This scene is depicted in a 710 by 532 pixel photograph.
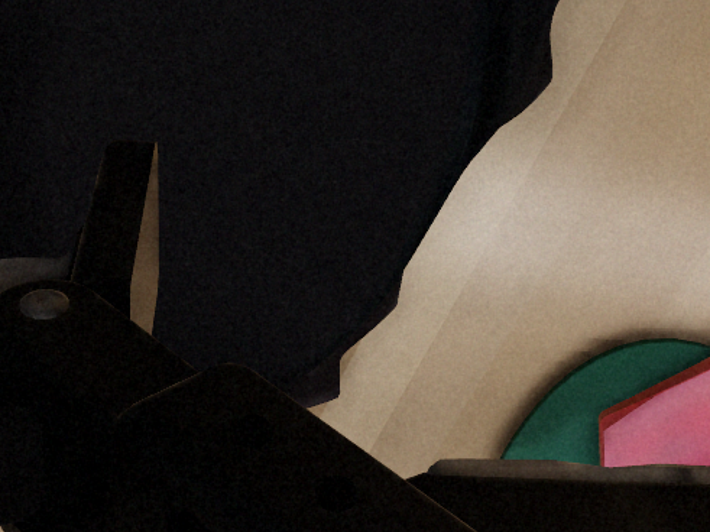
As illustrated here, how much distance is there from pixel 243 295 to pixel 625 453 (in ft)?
0.850

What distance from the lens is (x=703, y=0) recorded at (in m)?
0.416

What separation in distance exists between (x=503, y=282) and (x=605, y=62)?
0.093 metres

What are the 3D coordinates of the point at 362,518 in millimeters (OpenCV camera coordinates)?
(0, 17, 83)

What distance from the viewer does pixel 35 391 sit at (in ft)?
0.338

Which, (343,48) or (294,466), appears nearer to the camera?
(294,466)

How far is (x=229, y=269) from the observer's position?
0.283 m

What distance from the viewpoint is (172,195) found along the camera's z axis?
0.912 ft

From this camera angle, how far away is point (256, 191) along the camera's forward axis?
0.922ft

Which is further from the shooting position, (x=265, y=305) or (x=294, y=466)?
(x=265, y=305)

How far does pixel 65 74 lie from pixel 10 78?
15mm

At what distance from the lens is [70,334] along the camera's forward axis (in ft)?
0.351

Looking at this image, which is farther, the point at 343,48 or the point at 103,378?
the point at 343,48

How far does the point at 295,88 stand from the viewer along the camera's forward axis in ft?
0.914

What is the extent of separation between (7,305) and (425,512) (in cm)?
4.7

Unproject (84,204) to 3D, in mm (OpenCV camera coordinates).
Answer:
(-62, -14, 275)

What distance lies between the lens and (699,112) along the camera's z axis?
0.437m

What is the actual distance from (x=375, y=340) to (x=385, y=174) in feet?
0.654

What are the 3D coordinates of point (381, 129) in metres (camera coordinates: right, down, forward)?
(0.006, -0.032, 0.283)

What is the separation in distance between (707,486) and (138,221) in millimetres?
64

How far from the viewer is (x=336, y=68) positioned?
279mm
